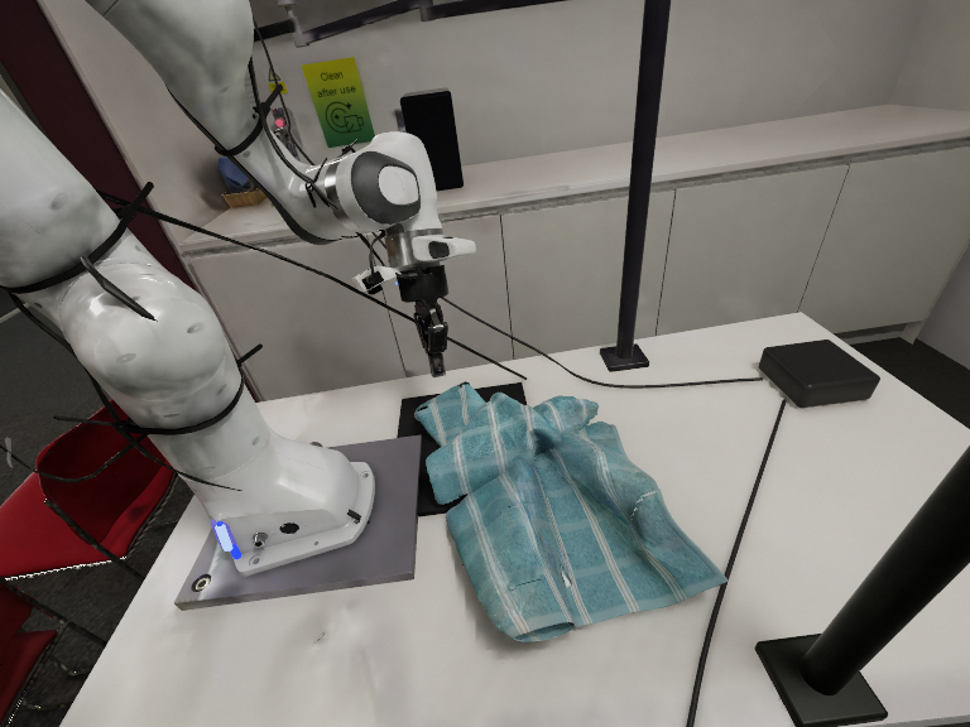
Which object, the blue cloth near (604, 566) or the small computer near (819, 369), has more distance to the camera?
the small computer

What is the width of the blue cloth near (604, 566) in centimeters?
about 25.0 cm

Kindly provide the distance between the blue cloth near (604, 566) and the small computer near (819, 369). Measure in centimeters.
about 49.9 cm

